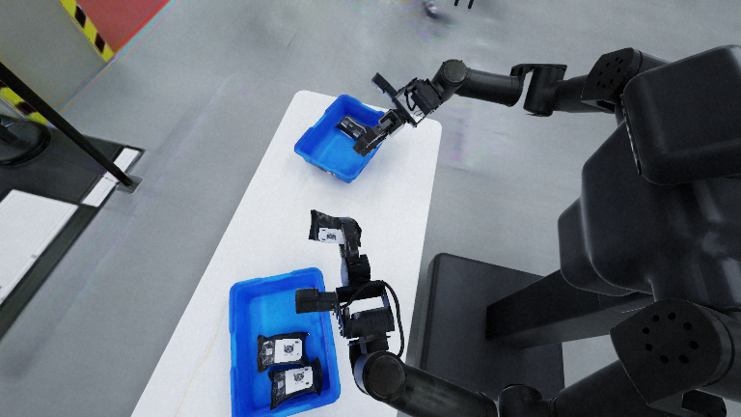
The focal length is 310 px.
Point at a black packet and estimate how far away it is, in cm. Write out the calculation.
Location: (324, 230)
Edges: (325, 243), (328, 215)
Size in the image = √((328 − 325)² + (243 − 215)²) = 28 px
Actual size ≈ 7.0 cm
Depth = focal length × actual size ÷ size in the image = 310 × 7.0 ÷ 28 = 77.5 cm
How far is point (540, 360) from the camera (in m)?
1.280
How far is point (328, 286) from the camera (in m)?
0.885
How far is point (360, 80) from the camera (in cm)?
241.0
